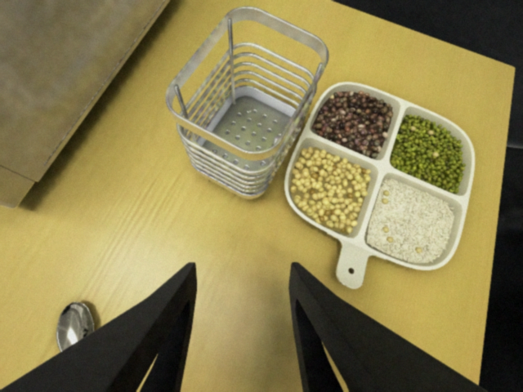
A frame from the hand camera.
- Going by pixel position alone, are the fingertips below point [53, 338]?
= no
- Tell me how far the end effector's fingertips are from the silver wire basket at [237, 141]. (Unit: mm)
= 165
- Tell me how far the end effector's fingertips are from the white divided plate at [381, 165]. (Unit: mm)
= 191
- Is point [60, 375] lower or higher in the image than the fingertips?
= lower
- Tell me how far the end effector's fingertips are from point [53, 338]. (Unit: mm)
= 194
